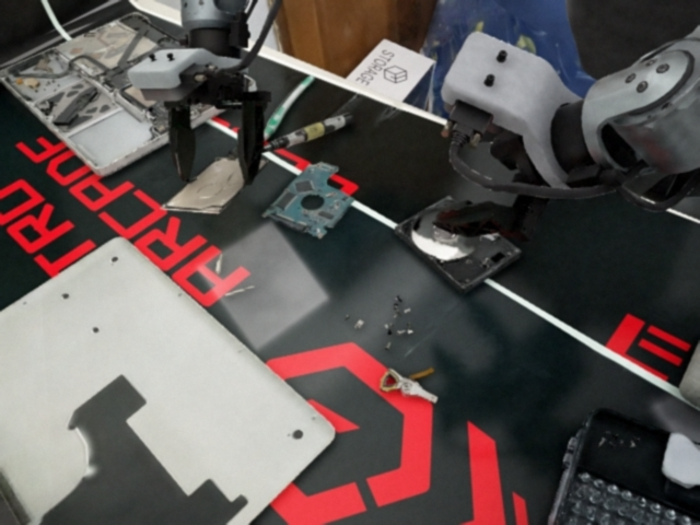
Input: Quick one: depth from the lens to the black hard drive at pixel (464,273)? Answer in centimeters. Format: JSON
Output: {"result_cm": 52.3}
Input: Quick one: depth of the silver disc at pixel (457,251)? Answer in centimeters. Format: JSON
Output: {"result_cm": 53.7}
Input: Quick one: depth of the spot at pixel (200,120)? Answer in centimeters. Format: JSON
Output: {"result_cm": 71.2}
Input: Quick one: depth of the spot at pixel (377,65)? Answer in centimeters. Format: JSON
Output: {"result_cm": 151.0}
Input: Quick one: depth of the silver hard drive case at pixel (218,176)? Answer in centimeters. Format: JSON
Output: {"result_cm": 59.6}
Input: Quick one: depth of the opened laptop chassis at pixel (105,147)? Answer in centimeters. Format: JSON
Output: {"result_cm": 69.5}
